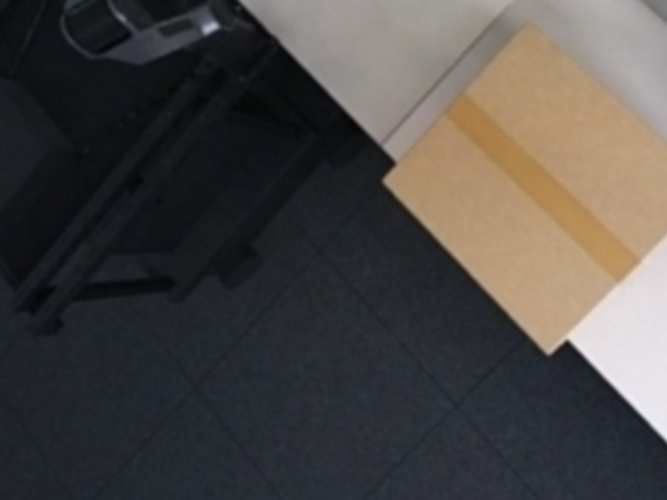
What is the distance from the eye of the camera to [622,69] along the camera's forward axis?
3.781 ft

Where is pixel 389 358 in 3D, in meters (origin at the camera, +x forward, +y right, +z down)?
(2.156, 0.177, 0.304)

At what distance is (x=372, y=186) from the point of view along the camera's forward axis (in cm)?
216.9

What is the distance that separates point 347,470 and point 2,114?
4.305ft

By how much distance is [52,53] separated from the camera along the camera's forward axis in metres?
1.696

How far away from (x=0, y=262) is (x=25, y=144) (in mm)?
297

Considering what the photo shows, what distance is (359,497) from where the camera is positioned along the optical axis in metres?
2.206

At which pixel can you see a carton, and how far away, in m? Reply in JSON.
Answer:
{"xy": [552, 214], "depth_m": 1.018}

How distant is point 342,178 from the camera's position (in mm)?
2212

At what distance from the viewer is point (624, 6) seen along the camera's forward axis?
1.147 m

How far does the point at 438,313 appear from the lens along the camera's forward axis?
208.7 centimetres

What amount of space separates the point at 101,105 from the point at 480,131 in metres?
0.921

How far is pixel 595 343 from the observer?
46.73 inches

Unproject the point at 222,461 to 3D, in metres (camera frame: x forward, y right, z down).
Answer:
(2.406, -0.313, 0.630)

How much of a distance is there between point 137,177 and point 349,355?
0.876m
